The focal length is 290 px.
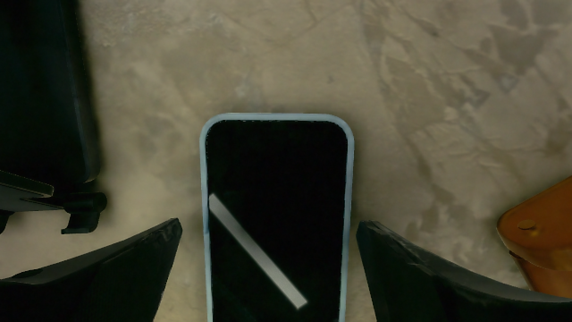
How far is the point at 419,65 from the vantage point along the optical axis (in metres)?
0.143

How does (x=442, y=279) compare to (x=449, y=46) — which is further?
(x=449, y=46)

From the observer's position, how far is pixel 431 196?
15.4cm

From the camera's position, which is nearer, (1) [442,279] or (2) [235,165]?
(1) [442,279]

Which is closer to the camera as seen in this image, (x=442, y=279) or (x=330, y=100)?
(x=442, y=279)

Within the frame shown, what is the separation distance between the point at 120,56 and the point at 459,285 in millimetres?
174

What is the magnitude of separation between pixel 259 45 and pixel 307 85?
0.103 ft

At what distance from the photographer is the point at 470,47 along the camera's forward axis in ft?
0.462

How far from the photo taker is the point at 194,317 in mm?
173

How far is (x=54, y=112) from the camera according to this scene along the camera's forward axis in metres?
0.146

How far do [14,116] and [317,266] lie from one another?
0.174 meters

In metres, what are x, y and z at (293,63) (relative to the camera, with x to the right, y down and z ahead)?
(0.004, -0.050, 0.146)

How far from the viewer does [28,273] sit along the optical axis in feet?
0.254

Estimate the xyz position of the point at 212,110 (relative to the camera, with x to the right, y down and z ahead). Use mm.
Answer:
(-39, -27, 152)

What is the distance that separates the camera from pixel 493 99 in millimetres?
144

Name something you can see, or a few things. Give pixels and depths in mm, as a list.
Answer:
- phone (245, 161): 141 mm

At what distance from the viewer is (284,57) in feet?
0.478

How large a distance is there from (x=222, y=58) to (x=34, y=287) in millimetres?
118
